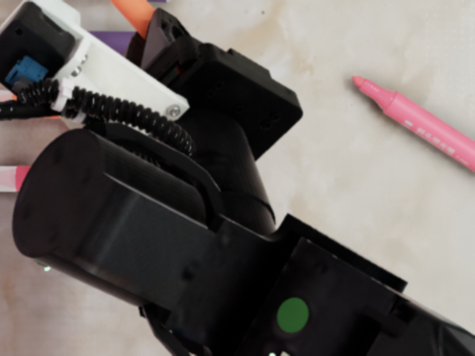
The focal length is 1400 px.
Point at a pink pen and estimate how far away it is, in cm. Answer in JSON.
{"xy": [448, 144], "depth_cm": 81.9}
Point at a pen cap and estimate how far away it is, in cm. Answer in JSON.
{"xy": [0, 173], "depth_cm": 82.0}
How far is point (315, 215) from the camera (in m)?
0.836
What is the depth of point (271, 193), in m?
0.835
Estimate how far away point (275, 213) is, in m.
0.836
